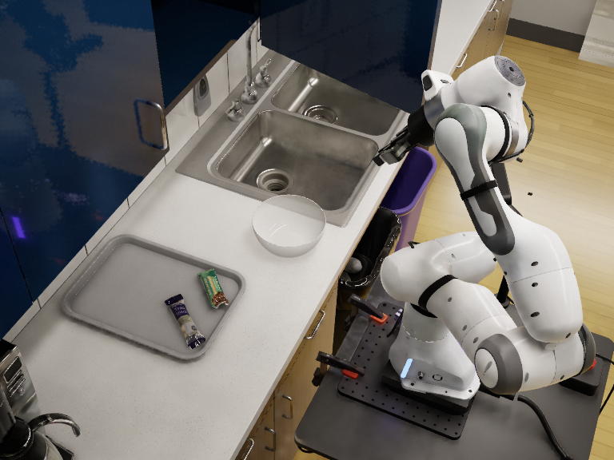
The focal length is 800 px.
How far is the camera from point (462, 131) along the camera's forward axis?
130.8cm

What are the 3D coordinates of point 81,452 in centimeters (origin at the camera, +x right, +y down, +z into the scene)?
(-49.6, 48.9, 175.8)

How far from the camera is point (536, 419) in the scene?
186.5cm

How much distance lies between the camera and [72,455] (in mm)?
1739

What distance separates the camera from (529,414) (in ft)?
6.15

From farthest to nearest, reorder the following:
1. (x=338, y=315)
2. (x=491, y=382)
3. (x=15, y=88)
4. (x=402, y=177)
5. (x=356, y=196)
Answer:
(x=402, y=177) > (x=338, y=315) > (x=356, y=196) > (x=491, y=382) > (x=15, y=88)

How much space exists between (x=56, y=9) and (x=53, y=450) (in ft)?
3.03

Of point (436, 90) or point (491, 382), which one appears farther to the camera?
point (436, 90)

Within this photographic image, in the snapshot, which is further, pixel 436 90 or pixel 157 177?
pixel 157 177

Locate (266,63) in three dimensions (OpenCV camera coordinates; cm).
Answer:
(-13.6, -56.2, 270.1)

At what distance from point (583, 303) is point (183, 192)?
1.74 m

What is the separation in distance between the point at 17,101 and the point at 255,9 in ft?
2.68

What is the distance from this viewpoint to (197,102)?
2.24 m

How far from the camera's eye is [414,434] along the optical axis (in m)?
1.83

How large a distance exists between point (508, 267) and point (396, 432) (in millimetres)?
652

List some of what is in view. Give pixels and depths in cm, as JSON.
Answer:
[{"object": "grey tray", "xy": [108, 303], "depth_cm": 204.4}, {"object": "tap spout", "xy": [249, 36], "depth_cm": 247.9}, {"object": "green wrapped snack bar", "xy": [215, 290], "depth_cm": 205.0}, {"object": "translucent bowl", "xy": [292, 231], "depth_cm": 224.5}, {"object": "steel coffee carafe", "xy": [37, 450], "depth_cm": 157.2}]

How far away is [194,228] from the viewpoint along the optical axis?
224.5 centimetres

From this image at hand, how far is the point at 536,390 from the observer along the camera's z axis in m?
1.92
